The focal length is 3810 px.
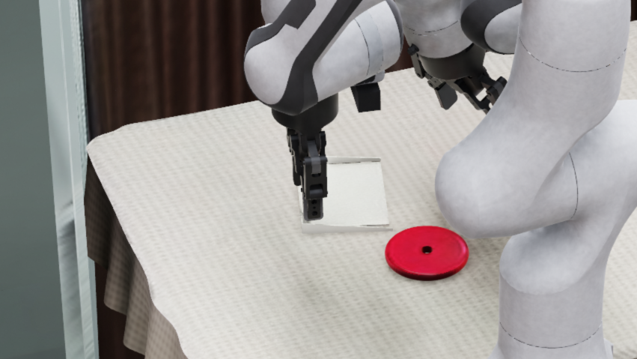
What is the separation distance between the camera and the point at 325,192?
4.223 m

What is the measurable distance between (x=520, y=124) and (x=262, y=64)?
321 millimetres

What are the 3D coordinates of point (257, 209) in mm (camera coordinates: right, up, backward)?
(-72, -35, -4484)

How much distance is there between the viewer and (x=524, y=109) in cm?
382.9

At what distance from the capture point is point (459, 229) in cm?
390.5

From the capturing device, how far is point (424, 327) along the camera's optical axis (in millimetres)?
4296

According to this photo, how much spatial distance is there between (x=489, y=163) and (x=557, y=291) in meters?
0.186

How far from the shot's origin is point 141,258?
14.517ft

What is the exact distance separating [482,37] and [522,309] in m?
0.314

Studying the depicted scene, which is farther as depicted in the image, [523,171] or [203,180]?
[203,180]

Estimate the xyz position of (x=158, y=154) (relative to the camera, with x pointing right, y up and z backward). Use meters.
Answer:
(-0.192, 0.031, -4.579)

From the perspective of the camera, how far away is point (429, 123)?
15.156 feet

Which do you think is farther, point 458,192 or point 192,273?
point 192,273

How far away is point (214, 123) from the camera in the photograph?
4629 mm

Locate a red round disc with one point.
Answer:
(435, 253)

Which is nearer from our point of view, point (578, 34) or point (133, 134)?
point (578, 34)

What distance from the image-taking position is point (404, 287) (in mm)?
4357

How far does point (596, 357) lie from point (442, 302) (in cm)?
33.2
